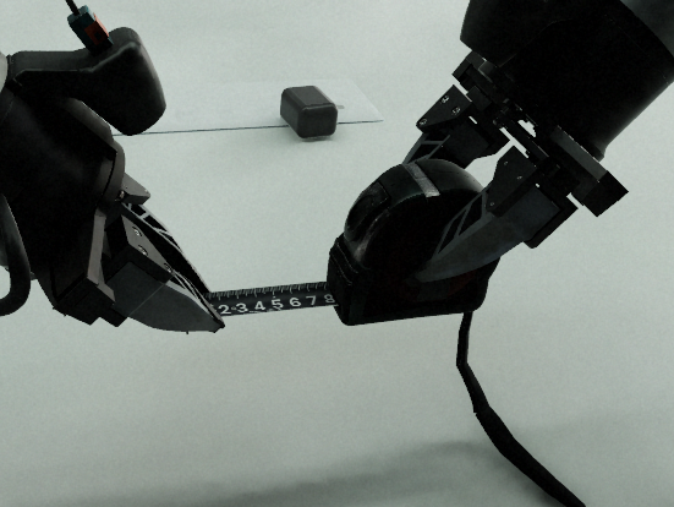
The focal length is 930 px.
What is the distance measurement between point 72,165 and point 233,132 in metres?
0.54

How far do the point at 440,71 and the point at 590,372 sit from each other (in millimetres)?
549

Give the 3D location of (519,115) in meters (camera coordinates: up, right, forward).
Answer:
(0.070, 0.092, 0.474)

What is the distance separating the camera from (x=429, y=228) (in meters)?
0.48

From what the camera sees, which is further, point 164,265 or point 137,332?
point 137,332

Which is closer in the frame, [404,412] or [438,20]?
[404,412]

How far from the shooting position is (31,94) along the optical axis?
0.38 m

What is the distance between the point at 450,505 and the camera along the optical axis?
21.71 inches

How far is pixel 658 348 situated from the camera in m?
0.70

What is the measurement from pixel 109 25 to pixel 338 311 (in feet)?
2.48

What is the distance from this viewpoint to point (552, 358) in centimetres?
68.0

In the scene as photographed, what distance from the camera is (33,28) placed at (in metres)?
1.10

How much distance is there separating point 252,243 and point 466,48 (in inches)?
22.05

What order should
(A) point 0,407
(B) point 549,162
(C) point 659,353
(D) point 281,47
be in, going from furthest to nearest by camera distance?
(D) point 281,47 → (C) point 659,353 → (A) point 0,407 → (B) point 549,162

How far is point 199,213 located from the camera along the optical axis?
0.79 metres

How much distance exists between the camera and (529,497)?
0.56 meters

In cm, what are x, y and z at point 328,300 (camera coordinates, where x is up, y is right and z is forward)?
(-2.6, -0.5, 51.7)

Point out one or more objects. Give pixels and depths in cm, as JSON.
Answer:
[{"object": "tape measure", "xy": [404, 199], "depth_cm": 47.8}]
